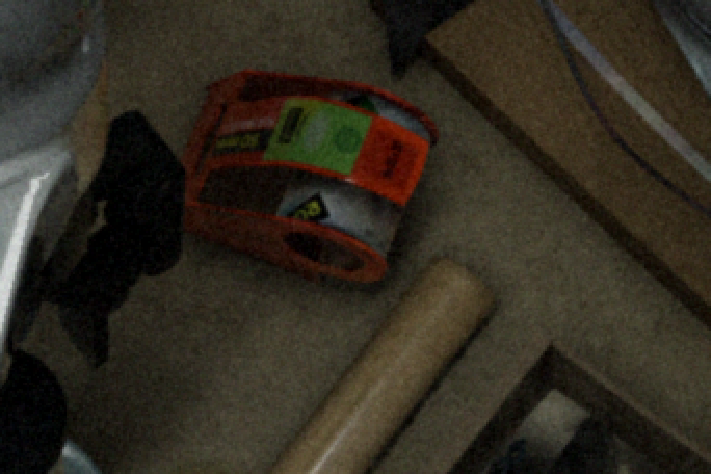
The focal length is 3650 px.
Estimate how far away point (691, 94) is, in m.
1.345
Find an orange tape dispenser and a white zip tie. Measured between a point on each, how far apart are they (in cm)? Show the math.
Orange tape dispenser: pixel (335, 177), depth ≈ 127.0 cm
White zip tie: pixel (685, 150), depth ≈ 133.5 cm
Offset in the image plane ≈ 13.1 cm
Depth offset = 133.5 − 127.0 = 6.5 cm
Straight-line distance = √(offset in the image plane² + depth offset²) = √(13.1² + 6.5²) = 14.6 cm
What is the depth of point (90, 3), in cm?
98.0
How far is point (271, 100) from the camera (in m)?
1.301
